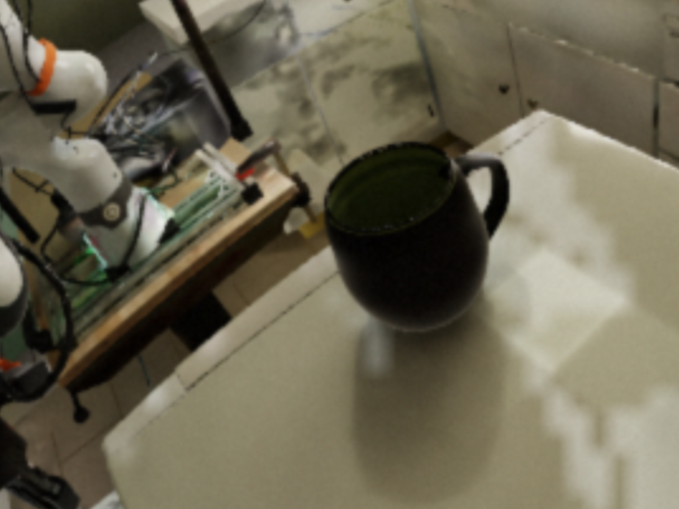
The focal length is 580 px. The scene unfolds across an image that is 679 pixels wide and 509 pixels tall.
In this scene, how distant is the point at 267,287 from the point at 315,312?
1683 millimetres

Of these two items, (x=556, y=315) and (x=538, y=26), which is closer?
(x=556, y=315)

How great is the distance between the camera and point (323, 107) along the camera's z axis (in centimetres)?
196.4

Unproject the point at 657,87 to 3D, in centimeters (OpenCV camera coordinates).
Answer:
(70.8, -39.5, 114.7)

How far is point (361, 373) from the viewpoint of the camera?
40.3 centimetres

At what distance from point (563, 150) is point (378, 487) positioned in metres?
0.34

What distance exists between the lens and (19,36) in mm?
753

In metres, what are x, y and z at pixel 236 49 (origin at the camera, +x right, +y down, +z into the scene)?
(-0.333, -0.631, 1.723)

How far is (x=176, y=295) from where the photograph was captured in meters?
1.10

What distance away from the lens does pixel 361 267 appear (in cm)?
35.2

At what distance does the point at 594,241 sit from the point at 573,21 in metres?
1.10

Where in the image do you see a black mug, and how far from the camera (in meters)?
[409, 229], 0.330 meters

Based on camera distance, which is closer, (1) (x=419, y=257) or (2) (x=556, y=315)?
(1) (x=419, y=257)

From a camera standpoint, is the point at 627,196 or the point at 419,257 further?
the point at 627,196

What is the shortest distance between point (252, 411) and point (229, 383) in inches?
1.46

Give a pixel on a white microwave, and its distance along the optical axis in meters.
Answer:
(323,505), 0.342 meters

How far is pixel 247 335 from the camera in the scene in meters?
0.47

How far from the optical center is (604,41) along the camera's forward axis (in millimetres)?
1220

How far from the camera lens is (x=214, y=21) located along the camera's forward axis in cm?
161.4
